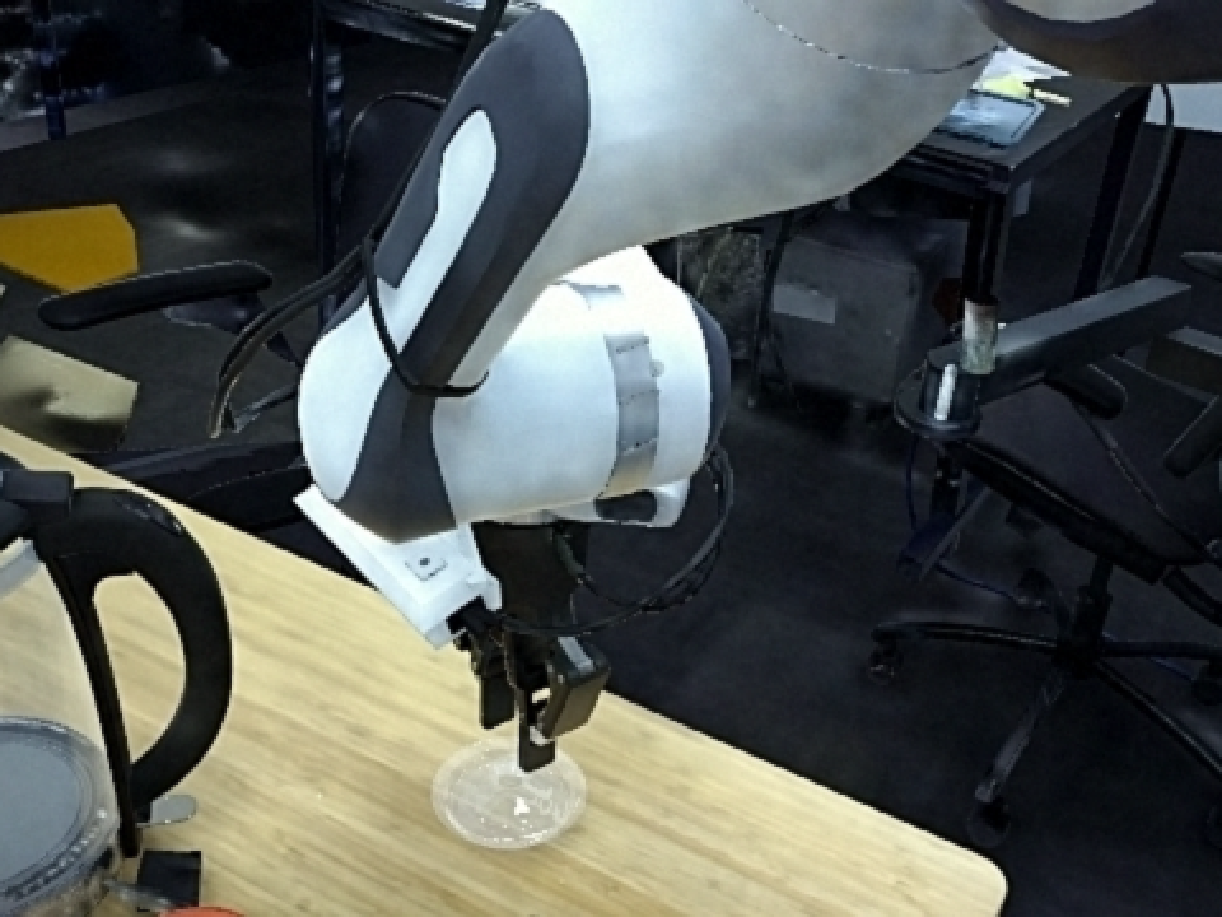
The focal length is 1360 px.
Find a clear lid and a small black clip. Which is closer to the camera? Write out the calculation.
Clear lid: pixel (492, 806), depth ≈ 80.5 cm
Small black clip: pixel (156, 890), depth ≈ 72.2 cm
Comparison: 72.2 < 80.5
Closer: small black clip
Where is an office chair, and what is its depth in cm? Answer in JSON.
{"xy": [1197, 487], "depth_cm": 180.1}
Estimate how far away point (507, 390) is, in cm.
52.7
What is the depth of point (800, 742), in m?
2.015
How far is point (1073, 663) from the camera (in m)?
2.027
